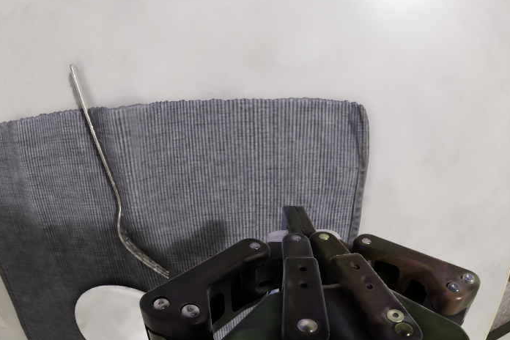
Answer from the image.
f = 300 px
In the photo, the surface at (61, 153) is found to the left of the gripper.
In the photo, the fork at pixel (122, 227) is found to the left of the gripper.
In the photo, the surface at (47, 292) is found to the left of the gripper.
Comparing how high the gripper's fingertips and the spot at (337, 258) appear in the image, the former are higher.
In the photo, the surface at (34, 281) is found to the left of the gripper.
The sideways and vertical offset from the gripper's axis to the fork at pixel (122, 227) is 13.1cm left and 3.6cm down.
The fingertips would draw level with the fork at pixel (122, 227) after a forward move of 5.8cm.
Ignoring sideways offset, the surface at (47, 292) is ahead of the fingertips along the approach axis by 6.9cm.
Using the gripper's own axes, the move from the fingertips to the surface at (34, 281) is 27.4cm left, 12.2cm down and 7.1cm forward.
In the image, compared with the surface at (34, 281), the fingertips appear higher.
